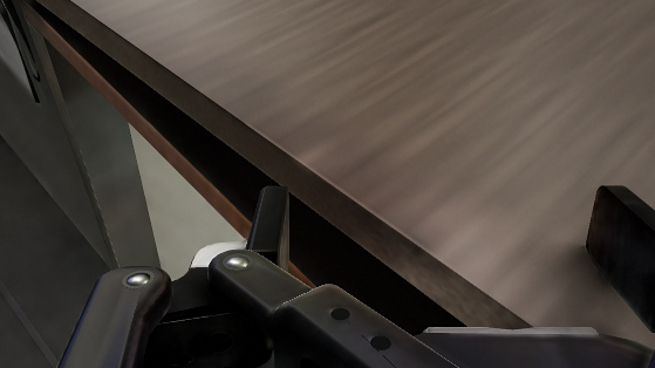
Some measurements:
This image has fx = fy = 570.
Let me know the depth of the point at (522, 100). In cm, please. 21.6
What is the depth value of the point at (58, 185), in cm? 56.9
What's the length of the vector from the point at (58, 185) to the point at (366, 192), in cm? 47.9
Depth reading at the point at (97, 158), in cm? 42.7
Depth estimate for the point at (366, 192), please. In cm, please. 18.1
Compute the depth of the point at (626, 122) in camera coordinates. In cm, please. 20.6
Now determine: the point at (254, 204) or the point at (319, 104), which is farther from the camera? point at (254, 204)
